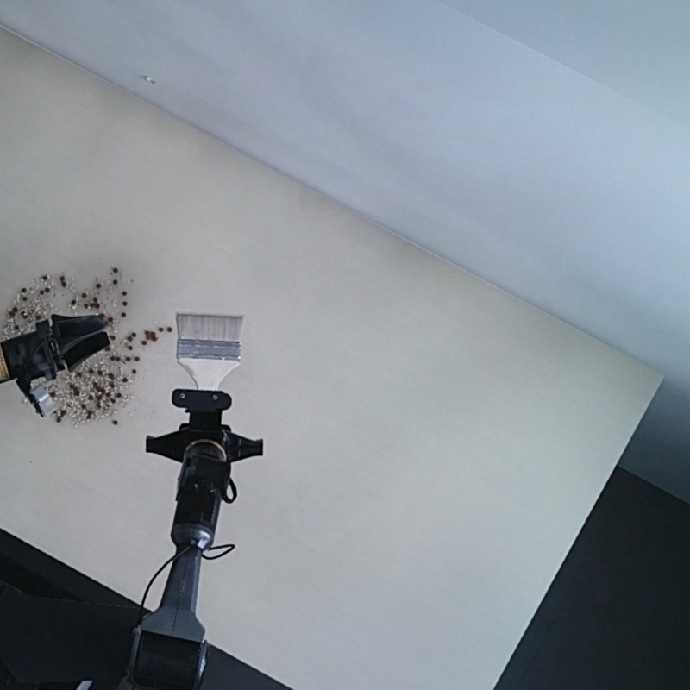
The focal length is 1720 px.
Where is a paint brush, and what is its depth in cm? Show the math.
Location: (212, 334)
Opposite edges: (176, 349), (240, 352)
Apparent size = √((240 − 176)² + (352 − 349)²) = 64 px
Real size ≈ 9.3 cm
Distance from the camera = focal length × real size ÷ apparent size = 1720 × 9.3 ÷ 64 = 249.9 cm
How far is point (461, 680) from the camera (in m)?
2.585
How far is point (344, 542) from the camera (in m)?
2.626
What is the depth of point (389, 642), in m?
2.598
